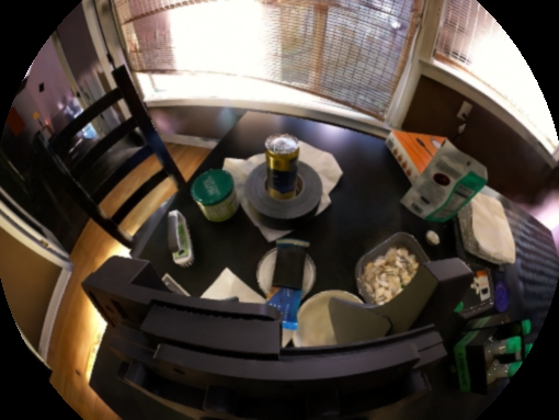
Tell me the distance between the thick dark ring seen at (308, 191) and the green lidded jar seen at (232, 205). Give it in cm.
15.1 centimetres

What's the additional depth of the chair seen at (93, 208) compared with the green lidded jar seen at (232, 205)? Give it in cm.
10.4 centimetres

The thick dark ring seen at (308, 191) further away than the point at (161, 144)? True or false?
false

